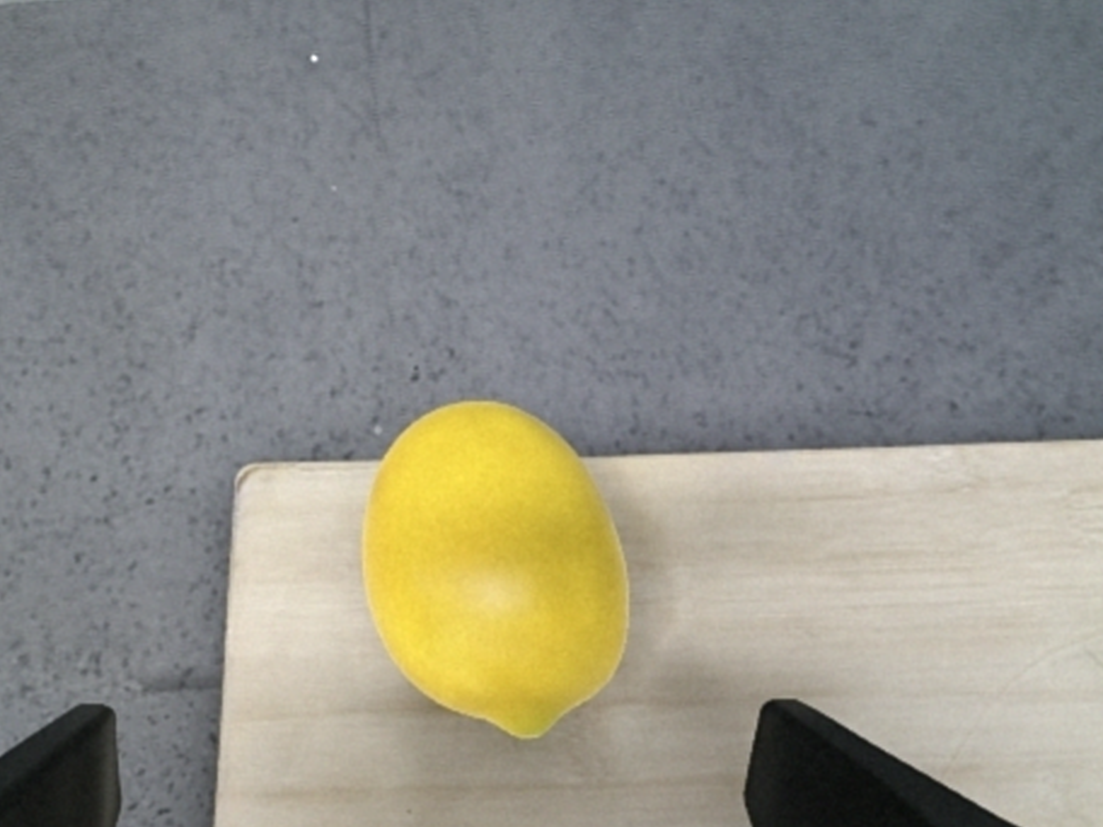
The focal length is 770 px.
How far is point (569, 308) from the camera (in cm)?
28.3
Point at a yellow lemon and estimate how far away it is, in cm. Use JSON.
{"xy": [470, 576], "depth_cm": 16.5}
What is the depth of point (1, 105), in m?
0.323
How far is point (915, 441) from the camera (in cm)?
26.2
